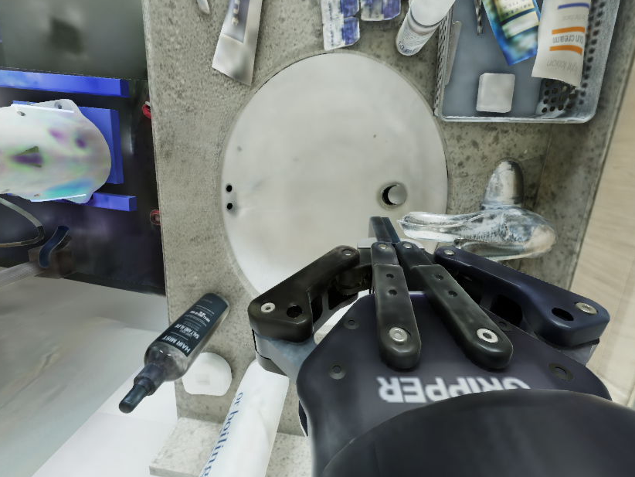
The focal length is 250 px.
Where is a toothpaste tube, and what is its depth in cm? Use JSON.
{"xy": [237, 60], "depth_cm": 32.9}
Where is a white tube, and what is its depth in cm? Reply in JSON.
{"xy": [553, 56], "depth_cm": 25.1}
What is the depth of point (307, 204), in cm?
50.4
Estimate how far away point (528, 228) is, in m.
0.254
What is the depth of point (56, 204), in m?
0.533
